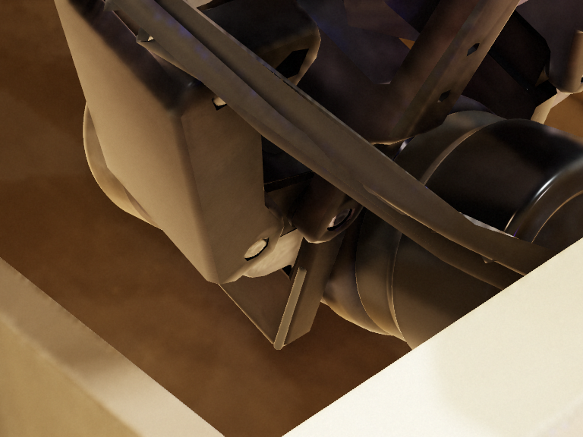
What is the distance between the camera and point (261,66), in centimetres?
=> That's 19.7 centimetres.
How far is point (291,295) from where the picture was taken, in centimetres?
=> Maybe 29.5 centimetres.
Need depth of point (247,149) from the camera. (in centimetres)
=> About 23.1 centimetres.
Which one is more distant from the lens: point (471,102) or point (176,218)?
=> I think point (471,102).
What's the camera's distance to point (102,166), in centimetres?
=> Roughly 34.2 centimetres.
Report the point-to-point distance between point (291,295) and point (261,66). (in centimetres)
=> About 10.2 centimetres.
